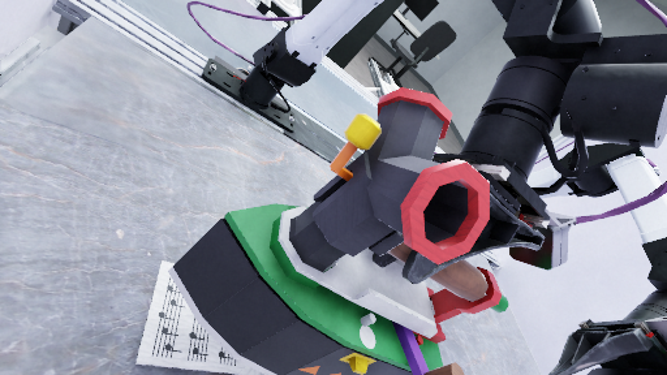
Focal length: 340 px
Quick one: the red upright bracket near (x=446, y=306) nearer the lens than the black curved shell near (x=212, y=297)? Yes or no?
no
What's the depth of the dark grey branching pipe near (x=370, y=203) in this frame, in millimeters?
194
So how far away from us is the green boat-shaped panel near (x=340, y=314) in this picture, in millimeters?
247
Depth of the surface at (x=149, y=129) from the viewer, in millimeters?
452
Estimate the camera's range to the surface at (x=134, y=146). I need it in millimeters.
421
